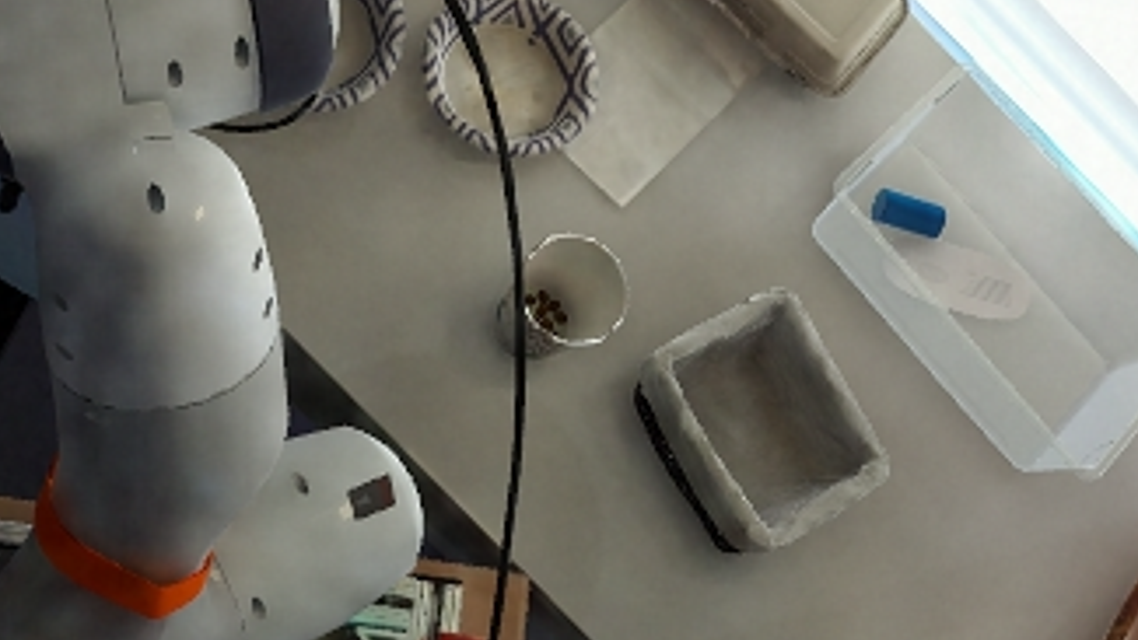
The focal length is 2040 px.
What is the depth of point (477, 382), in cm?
163.2
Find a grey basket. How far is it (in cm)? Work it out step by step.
Pixel: (786, 435)
Edges: (699, 325), (813, 527)
Size in pixels = √((813 - 699)² + (527 - 325)²) = 232 px
True size ≈ 18.4 cm
Depth = focal length × true size / size in pixels = 2040 × 18.4 / 232 = 161.8 cm
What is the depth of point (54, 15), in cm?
91.9
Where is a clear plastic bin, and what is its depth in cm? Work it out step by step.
Pixel: (1031, 396)
Edges: (923, 363), (1102, 205)
Size in pixels = √((1102 - 923)² + (363 - 205)²) = 239 px
True size ≈ 21.2 cm
Depth = focal length × true size / size in pixels = 2040 × 21.2 / 239 = 181.0 cm
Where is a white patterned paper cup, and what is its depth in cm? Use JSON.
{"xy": [597, 288], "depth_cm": 162.4}
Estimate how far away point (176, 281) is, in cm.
91.9
